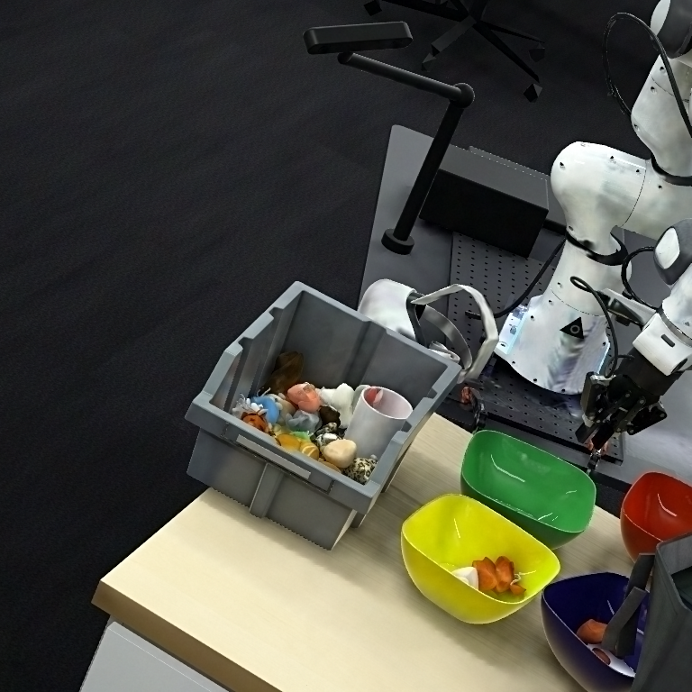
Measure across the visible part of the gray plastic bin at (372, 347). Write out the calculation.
True size ~ 27.9 cm
Edges: (221, 355), (399, 468)
Apparent size = sqrt((399 - 221)**2 + (468 - 355)**2) = 211 px
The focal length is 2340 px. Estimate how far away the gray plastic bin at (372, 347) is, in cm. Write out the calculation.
Depth = focal length * true size / apparent size = 2340 * 27.9 / 211 = 309.4 cm
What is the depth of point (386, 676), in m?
2.925
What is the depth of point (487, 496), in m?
3.381
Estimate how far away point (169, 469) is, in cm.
480.8
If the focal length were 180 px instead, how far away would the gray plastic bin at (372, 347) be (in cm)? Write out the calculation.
Depth = focal length * true size / apparent size = 180 * 27.9 / 211 = 23.8 cm
